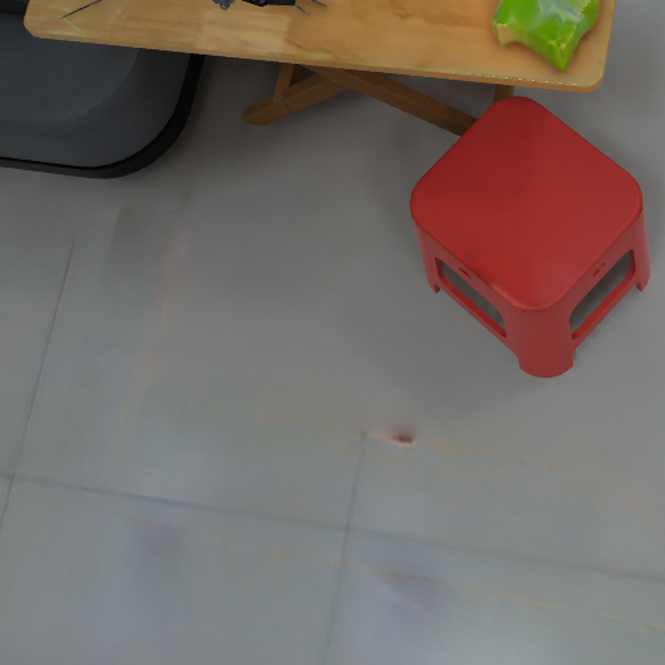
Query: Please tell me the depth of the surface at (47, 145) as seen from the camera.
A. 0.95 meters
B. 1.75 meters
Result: B
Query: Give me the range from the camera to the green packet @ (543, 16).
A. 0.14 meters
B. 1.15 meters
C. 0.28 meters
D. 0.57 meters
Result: B
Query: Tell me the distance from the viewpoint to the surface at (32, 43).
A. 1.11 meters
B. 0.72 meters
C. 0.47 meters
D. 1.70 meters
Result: D
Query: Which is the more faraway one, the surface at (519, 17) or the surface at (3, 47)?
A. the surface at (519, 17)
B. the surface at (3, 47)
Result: B
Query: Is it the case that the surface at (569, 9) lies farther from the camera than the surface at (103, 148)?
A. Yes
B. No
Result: B
